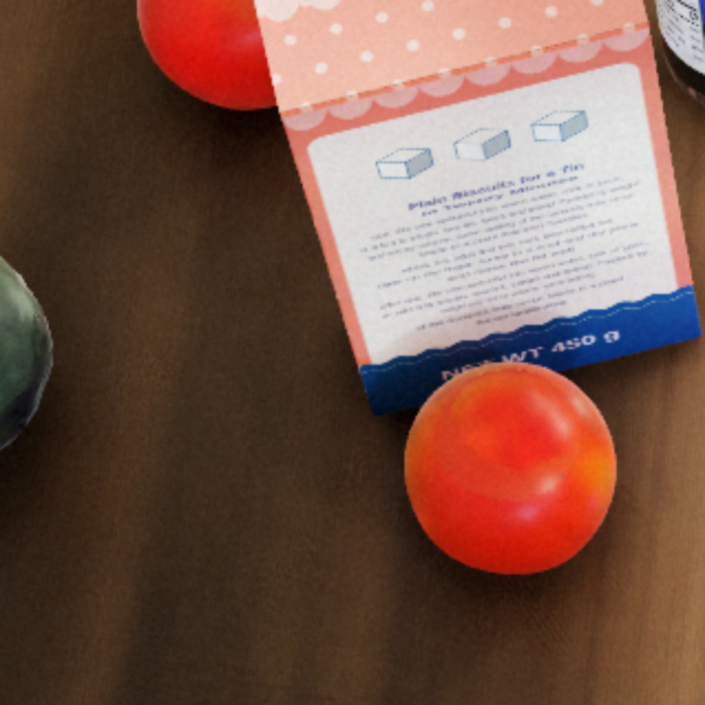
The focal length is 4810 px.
The z-distance from the camera to the red tomato near (540,460) is 4.2 ft.
The range from the camera to the surface at (427,306) is 4.3 ft.
By my estimate, the surface at (27,434) is 4.5 ft from the camera.
The surface at (195,193) lies at a distance from the red tomato near (540,460) of about 0.5 ft.
The direct distance between the surface at (47,549) and the surface at (427,306) works out to 0.4 ft.
